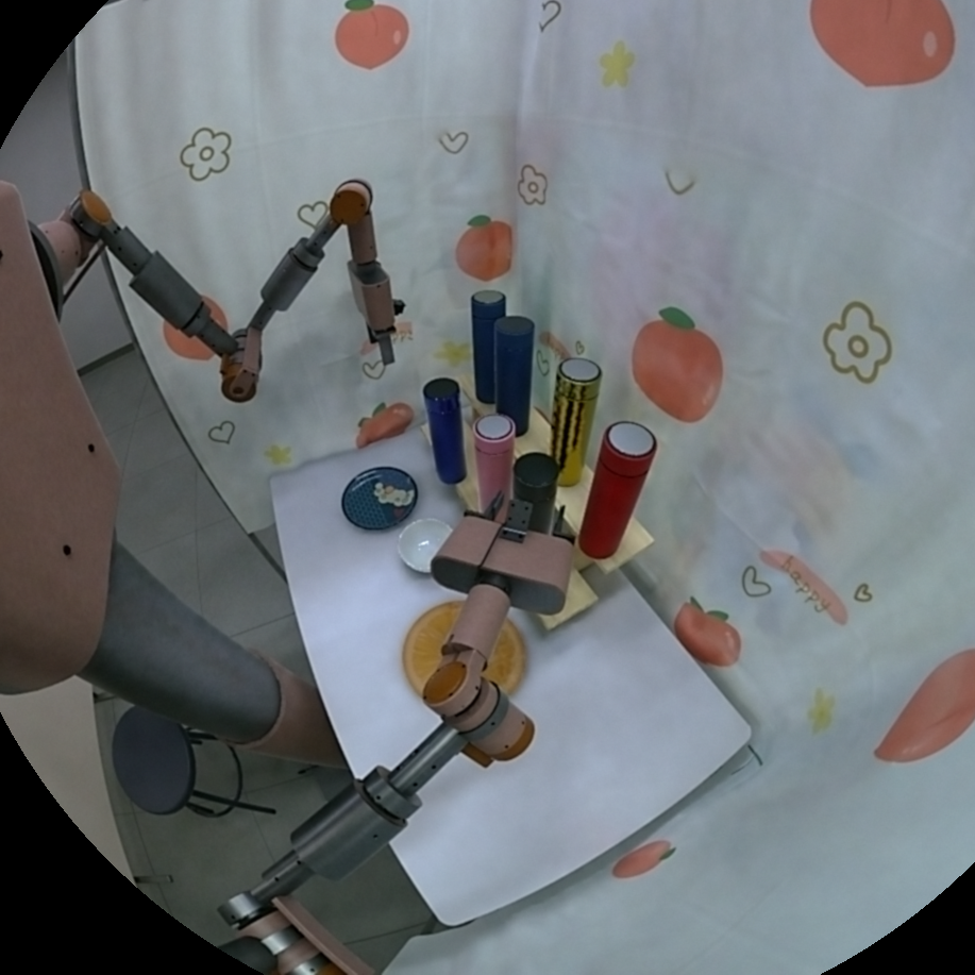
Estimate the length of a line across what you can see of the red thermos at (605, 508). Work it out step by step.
Physical span ≈ 6.3 cm
Edge pixels: (586, 502), (631, 517)
Apparent span = √((631 − 586)² + (517 − 502)²) = 47 px
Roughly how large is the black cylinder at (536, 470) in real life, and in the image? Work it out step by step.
Physical span ≈ 7.0 cm
Edge pixels: (536, 451), (536, 501)
Apparent span = 501 − 451 = 50 px
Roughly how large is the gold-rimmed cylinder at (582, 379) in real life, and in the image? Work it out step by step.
Physical span ≈ 6.1 cm
Edge pixels: (556, 379), (601, 379)
Apparent span = 601 − 556 = 45 px
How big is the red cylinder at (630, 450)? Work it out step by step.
Physical span ≈ 6.1 cm
Edge pixels: (602, 440), (653, 458)
Apparent span = √((653 − 602)² + (458 − 440)²) = 54 px
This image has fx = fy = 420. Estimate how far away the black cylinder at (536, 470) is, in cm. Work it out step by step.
Distance = focal length × physical span ÷ apparent span = 420 × 7.0 ÷ 50 = 58.8 cm
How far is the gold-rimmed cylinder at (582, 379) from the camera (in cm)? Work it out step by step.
Distance = focal length × physical span ÷ apparent span = 420 × 6.1 ÷ 45 = 56.9 cm
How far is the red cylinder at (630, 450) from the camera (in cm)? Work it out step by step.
Distance = focal length × physical span ÷ apparent span = 420 × 6.1 ÷ 54 = 47.4 cm
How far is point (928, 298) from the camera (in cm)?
24.2
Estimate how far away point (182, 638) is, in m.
0.292
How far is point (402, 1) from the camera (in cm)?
40.8
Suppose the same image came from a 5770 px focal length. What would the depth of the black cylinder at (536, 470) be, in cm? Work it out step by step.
Distance = focal length × physical span ÷ apparent span = 5770 × 7.0 ÷ 50 = 807.8 cm
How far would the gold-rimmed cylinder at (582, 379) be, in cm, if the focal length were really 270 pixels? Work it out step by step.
Distance = focal length × physical span ÷ apparent span = 270 × 6.1 ÷ 45 = 36.6 cm
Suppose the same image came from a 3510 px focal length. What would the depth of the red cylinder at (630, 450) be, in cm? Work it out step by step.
Distance = focal length × physical span ÷ apparent span = 3510 × 6.1 ÷ 54 = 396.5 cm
